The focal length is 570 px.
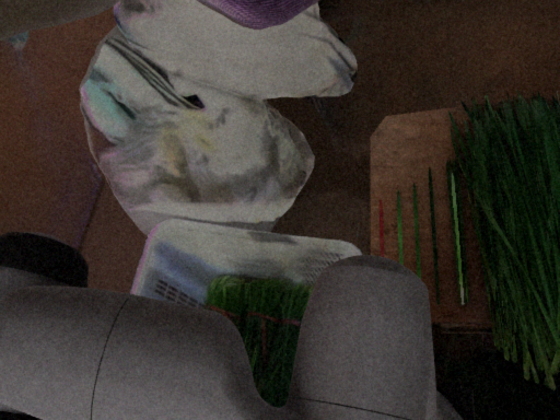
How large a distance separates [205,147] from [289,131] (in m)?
0.199

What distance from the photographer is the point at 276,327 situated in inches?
51.82

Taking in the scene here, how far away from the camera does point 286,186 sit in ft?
4.359

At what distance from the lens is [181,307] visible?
1.489 ft

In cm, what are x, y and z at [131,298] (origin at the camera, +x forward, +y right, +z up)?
(45.4, -11.7, -7.0)

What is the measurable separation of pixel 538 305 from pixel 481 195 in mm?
174

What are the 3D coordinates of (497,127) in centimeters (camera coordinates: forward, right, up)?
(87.2, 33.1, 12.6)

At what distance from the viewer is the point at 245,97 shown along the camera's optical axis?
4.330 feet

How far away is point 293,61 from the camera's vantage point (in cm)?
118.8

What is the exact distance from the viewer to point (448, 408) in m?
0.699

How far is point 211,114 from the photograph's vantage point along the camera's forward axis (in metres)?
1.318

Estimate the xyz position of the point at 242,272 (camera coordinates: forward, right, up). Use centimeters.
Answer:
(133.3, -8.8, -14.6)

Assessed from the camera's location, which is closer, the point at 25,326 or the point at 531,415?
the point at 25,326

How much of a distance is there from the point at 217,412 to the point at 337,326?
10.9 centimetres

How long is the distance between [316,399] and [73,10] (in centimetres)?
105.8

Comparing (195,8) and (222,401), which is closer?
(222,401)

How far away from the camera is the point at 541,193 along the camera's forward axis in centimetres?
81.8

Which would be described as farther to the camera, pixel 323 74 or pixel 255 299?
pixel 255 299

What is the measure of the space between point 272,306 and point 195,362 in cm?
93.9

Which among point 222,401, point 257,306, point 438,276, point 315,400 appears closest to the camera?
point 222,401

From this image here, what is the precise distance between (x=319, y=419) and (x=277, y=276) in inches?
34.20

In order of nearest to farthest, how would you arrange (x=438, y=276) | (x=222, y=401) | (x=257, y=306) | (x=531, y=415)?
(x=222, y=401)
(x=438, y=276)
(x=531, y=415)
(x=257, y=306)

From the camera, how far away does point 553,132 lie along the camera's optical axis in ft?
2.762
